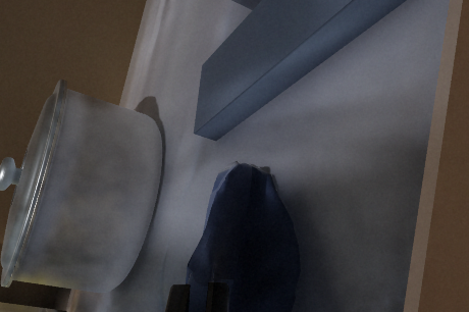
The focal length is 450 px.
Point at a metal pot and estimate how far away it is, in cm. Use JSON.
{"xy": [103, 194], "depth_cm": 32.9}
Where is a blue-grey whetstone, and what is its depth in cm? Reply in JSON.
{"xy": [261, 65], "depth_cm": 21.7}
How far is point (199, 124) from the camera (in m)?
0.271
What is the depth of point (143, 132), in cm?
36.7
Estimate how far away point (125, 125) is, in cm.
36.1
